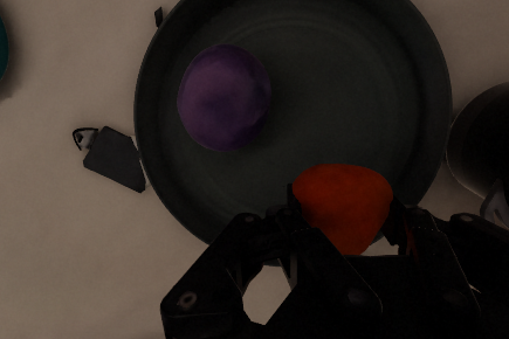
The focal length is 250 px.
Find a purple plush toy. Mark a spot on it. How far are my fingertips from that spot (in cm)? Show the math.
Where the fingertips would meet: at (332, 194), depth: about 16.9 cm
Purple plush toy: at (208, 91), depth: about 15.3 cm
Forward = object depth - fingertip depth = 15.3 - 16.9 = -1.6 cm
Right of the fingertips: about -7.9 cm
Down from the fingertips: about -6.4 cm
Total distance = sqrt(forward^2 + right^2 + down^2) = sqrt((-1.6)^2 + (-7.9)^2 + (-6.4)^2) = 10.3 cm
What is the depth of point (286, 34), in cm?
20.6
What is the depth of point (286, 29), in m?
0.20
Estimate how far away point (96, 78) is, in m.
0.23
